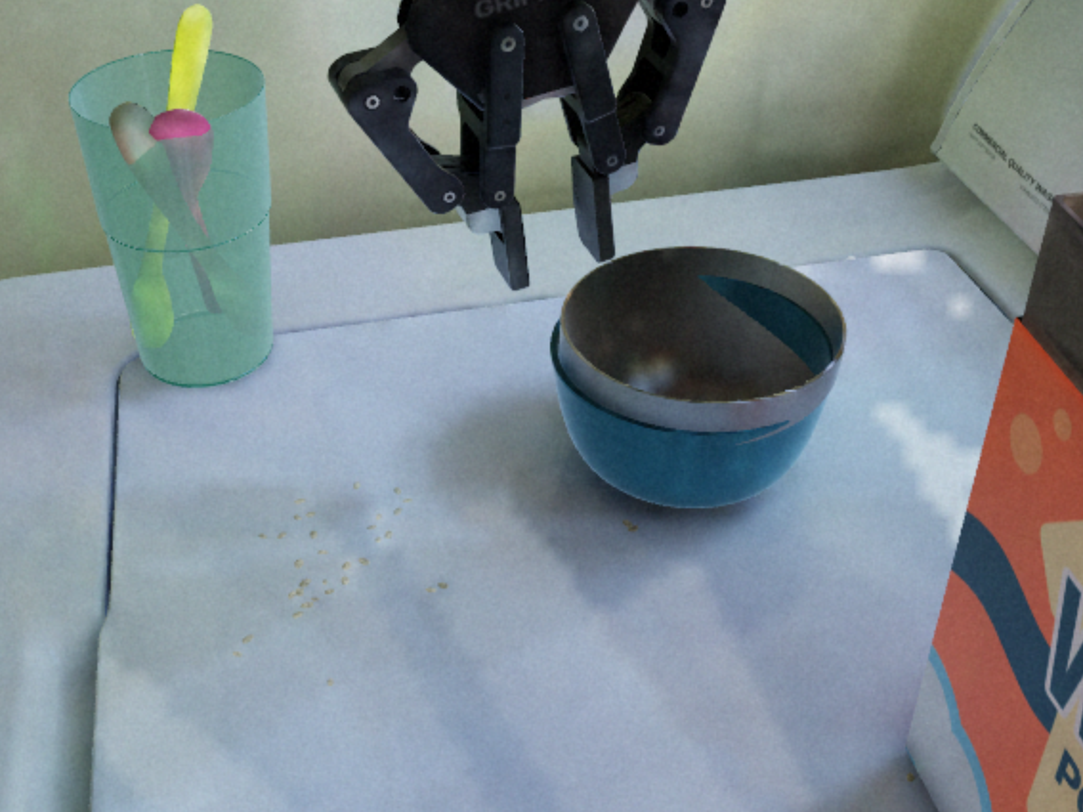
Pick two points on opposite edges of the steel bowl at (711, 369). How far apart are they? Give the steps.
Physical span ~ 11.7 cm
Edges: (561, 311), (840, 365)
Apparent span = sqrt((840 - 561)**2 + (365 - 311)**2) = 284 px
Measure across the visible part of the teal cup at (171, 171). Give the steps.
Physical span ~ 15.8 cm
Edges: (164, 49), (184, 387)
Apparent span = sqrt((184 - 164)**2 + (387 - 49)**2) = 339 px
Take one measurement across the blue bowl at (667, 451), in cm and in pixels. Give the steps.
Physical span ~ 9.8 cm
Edges: (558, 397), (792, 464)
Apparent span = sqrt((792 - 558)**2 + (464 - 397)**2) = 243 px
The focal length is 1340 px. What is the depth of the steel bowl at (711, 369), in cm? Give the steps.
Depth = focal length * physical span / apparent span = 1340 * 11.7 / 284 = 55.2 cm
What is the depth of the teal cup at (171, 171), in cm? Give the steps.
Depth = focal length * physical span / apparent span = 1340 * 15.8 / 339 = 62.5 cm
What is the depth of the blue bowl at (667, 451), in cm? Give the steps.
Depth = focal length * physical span / apparent span = 1340 * 9.8 / 243 = 54.0 cm
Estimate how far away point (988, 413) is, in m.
0.600
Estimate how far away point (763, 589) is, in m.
0.518
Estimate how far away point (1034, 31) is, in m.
0.709
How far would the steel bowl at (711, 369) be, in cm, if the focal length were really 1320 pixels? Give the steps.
Depth = focal length * physical span / apparent span = 1320 * 11.7 / 284 = 54.4 cm
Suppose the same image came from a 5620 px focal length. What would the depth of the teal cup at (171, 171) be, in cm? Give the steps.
Depth = focal length * physical span / apparent span = 5620 * 15.8 / 339 = 261.9 cm
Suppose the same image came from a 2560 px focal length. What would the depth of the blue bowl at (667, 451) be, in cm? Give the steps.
Depth = focal length * physical span / apparent span = 2560 * 9.8 / 243 = 103.2 cm
